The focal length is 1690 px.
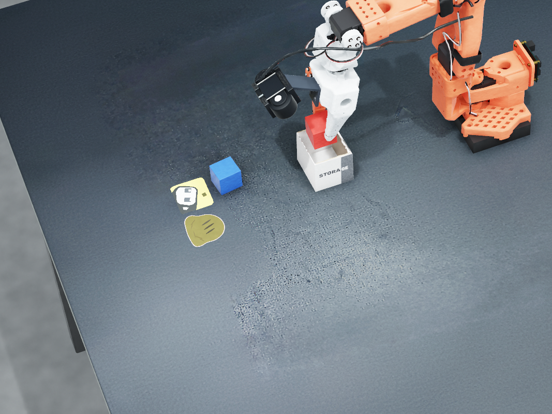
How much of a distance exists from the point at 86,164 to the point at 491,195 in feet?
1.674

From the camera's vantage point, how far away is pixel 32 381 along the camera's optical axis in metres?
2.826

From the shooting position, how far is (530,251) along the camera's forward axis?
6.591ft

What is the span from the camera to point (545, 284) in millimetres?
1976

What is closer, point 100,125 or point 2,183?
point 100,125

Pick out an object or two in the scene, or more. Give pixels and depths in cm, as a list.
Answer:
- blue cube (230, 178): 208.2 cm

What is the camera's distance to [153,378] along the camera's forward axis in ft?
6.323

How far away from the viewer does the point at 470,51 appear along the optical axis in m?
1.993

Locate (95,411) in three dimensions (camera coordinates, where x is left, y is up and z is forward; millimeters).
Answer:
(297, -335, 2780)

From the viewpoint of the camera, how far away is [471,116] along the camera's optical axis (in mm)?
2113

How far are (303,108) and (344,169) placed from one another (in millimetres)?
139

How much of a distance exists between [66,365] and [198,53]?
79.1 centimetres

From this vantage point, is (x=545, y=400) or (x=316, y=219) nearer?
(x=545, y=400)

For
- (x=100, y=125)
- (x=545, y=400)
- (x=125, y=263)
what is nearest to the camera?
(x=545, y=400)

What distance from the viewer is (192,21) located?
2297mm

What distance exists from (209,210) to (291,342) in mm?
226

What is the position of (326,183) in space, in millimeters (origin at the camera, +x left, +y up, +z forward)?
(-62, 29, 2085)

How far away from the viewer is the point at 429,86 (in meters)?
2.192
